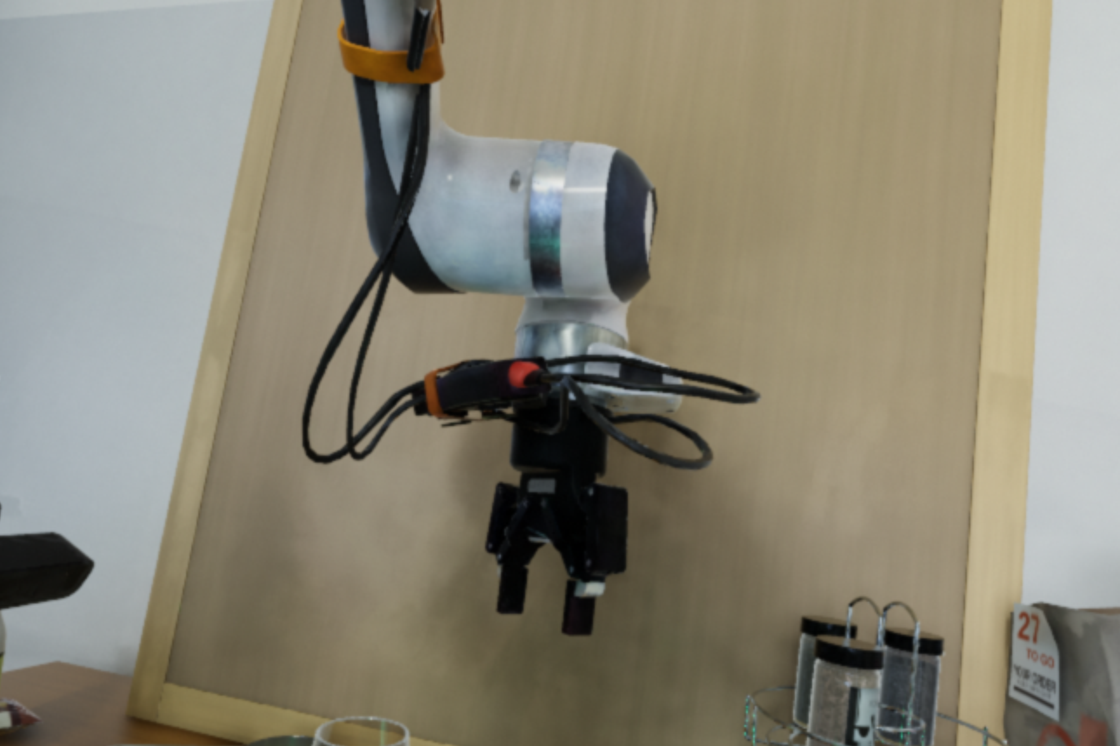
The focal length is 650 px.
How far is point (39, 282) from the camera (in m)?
1.032
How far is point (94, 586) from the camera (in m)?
0.963
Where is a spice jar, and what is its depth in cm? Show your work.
Pixel: (837, 701)
Edge pixels: (840, 742), (848, 668)
Size in pixels = √((848 - 840)² + (742 - 668)²) = 74 px
Physical size ≈ 4.9 cm
Depth = focal length × physical size / size in pixels = 650 × 4.9 / 74 = 43.0 cm
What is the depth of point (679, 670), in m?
0.633
